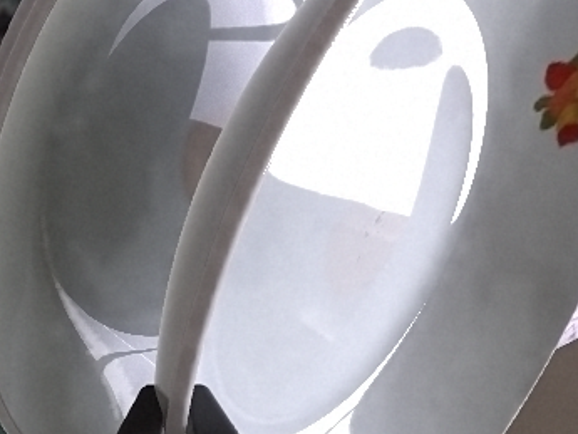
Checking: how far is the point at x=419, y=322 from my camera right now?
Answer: 0.235m
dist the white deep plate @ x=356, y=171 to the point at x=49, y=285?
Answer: 0.075m
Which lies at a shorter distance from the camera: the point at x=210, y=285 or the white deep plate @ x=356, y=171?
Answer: the point at x=210, y=285
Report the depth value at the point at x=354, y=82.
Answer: 0.163m
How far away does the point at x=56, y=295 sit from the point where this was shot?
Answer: 0.184m
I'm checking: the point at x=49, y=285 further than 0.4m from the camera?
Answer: nope
